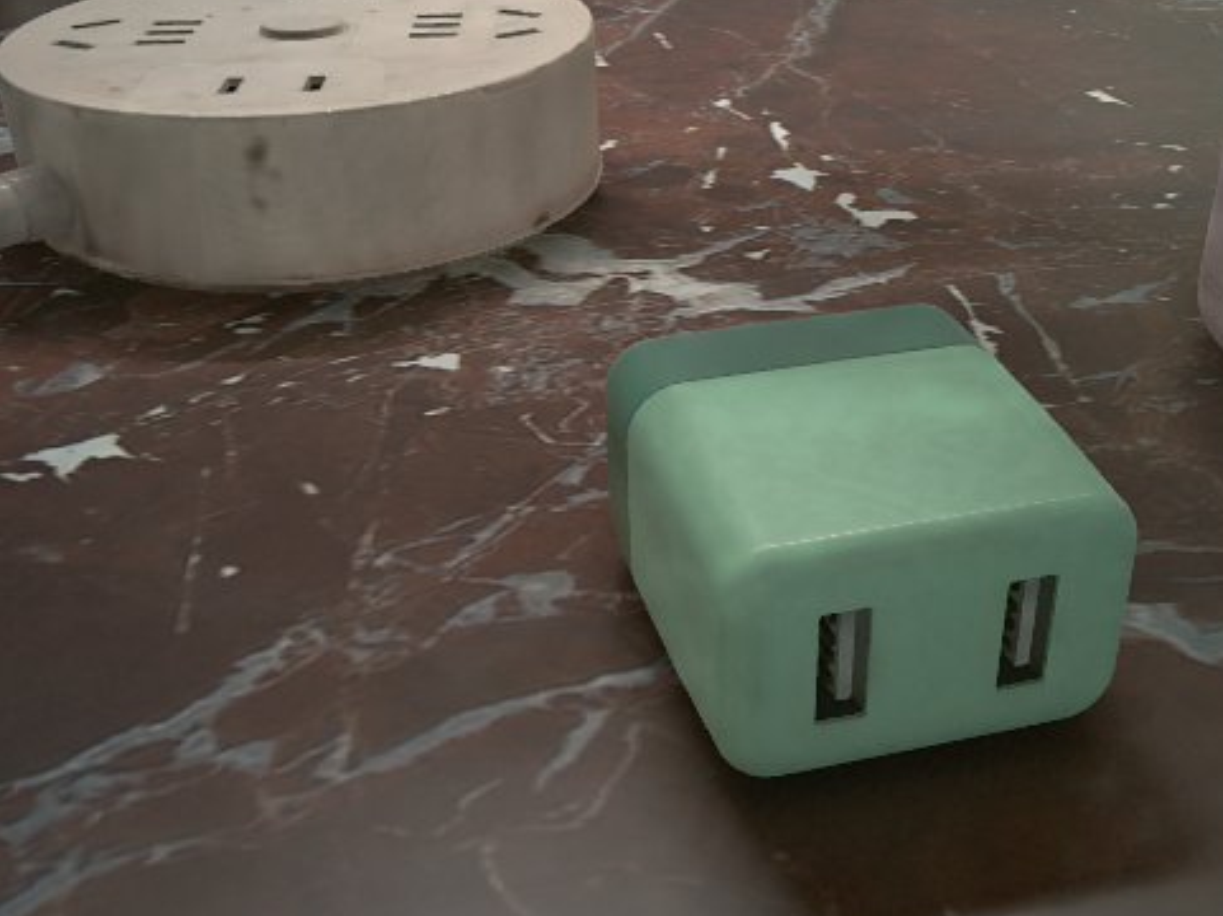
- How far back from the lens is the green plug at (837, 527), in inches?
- approximately 5.1 inches
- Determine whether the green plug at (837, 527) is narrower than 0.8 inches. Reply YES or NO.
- NO
